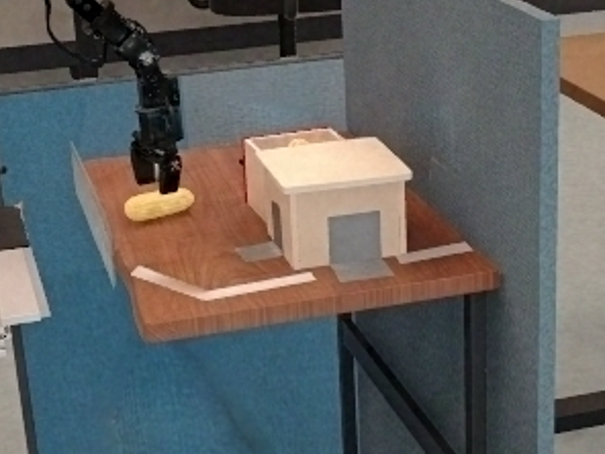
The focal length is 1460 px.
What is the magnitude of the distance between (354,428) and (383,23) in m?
0.69

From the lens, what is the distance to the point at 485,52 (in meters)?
1.59

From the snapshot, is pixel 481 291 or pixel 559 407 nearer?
pixel 481 291

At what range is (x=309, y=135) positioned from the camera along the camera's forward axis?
1.87 m

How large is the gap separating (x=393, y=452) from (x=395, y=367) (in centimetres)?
15.4

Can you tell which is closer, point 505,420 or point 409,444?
point 505,420

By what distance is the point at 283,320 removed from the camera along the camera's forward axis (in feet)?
5.16

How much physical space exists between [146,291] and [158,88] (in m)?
0.29

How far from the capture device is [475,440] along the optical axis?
1710 millimetres

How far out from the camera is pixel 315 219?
5.386ft

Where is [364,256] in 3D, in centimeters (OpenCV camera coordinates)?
(7.2, 3.4, 167.1)

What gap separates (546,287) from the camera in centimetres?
153.5

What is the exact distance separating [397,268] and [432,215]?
0.18m

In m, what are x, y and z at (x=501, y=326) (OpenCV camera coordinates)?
(0.228, 0.113, 1.657)

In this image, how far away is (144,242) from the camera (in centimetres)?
176.4

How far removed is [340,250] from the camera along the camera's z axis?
1661 mm

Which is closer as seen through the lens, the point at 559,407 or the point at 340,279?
the point at 340,279

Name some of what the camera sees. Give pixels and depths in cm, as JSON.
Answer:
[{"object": "white drawer cabinet", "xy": [303, 187], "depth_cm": 161.4}, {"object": "yellow corn", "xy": [140, 211], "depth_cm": 181.7}]
